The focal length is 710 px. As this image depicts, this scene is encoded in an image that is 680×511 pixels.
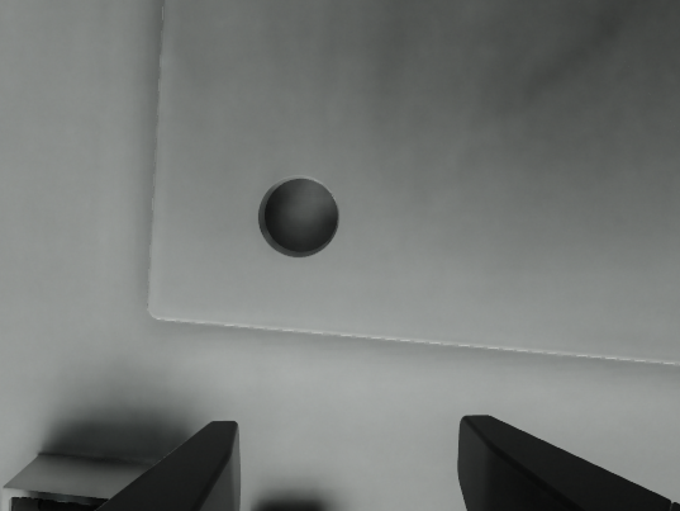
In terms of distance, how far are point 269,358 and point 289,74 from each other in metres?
0.06

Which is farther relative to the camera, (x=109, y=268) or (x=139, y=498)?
(x=109, y=268)

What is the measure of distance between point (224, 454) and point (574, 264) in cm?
9.2

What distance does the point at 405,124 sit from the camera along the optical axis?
0.15m

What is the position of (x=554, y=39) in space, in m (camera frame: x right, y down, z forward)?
(0.042, -0.043, 0.148)

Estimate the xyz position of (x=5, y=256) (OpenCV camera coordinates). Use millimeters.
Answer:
(-80, 0, 163)

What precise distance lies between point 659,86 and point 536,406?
0.238 ft

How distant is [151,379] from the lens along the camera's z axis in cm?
16.6

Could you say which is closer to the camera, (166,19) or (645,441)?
(166,19)

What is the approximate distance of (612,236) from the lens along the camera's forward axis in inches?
5.96

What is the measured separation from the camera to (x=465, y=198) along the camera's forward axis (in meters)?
0.15

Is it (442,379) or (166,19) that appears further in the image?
(442,379)

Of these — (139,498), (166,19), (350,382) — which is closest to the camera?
(139,498)

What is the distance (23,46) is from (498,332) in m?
0.12

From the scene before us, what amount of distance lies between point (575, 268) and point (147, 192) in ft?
0.31

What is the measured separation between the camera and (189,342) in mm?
165

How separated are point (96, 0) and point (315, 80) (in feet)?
0.18

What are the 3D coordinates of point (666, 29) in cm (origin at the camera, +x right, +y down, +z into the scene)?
(6.3, -4.4, 14.8)

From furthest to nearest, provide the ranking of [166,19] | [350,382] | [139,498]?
[350,382] > [166,19] > [139,498]

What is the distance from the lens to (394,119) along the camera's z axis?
0.488 ft

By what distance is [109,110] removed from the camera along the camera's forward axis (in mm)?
161

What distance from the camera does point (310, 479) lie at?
16.8 centimetres

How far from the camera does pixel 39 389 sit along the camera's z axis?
166mm
